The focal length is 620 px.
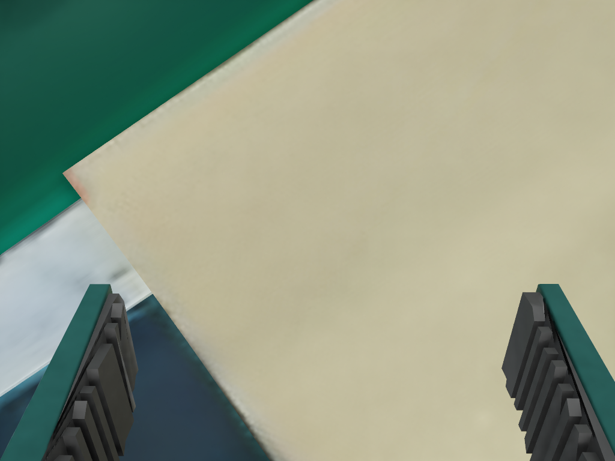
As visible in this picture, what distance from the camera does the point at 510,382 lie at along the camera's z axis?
13.0cm

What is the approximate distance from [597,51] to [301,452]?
0.670ft

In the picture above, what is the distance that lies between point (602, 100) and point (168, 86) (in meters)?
0.177

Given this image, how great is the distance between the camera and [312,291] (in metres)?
0.259

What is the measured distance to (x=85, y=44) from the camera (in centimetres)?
26.3

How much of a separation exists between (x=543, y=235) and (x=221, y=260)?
0.133 m

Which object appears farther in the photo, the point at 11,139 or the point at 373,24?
the point at 11,139

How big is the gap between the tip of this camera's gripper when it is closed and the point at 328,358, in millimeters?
136

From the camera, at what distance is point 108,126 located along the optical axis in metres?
0.266

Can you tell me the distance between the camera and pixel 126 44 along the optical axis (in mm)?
262

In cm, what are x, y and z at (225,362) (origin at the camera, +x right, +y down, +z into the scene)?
(-3.5, 5.7, 26.4)

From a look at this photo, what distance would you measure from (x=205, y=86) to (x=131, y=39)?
4.0 centimetres

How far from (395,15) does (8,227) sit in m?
0.189

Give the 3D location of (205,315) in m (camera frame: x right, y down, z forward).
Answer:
(-0.043, 0.036, 0.263)

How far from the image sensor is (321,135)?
0.253 metres

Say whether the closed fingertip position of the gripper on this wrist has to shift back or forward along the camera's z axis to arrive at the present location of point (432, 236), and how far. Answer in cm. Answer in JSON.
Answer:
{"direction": "forward", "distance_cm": 12.4}

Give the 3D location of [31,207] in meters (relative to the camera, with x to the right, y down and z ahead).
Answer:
(-0.121, -0.010, 0.271)

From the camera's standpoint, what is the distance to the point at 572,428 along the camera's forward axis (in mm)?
101

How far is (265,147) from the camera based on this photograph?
10.02 inches

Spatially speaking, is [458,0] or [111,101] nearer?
[458,0]

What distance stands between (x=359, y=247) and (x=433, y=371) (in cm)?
6.1

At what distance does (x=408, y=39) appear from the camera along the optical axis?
247 millimetres

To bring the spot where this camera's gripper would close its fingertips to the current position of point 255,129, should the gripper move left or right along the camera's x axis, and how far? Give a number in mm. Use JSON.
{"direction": "left", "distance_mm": 25}

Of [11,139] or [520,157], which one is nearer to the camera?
[520,157]

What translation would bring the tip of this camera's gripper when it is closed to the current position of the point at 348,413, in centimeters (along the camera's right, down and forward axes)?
(1.4, 5.7, 13.3)
